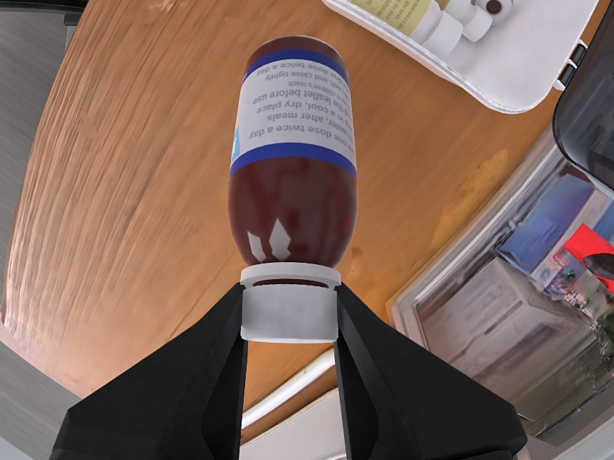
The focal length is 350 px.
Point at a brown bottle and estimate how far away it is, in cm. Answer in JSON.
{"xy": [292, 75], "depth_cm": 11.1}
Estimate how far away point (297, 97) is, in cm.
10.7
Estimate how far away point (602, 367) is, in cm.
16.5
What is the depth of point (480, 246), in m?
0.269
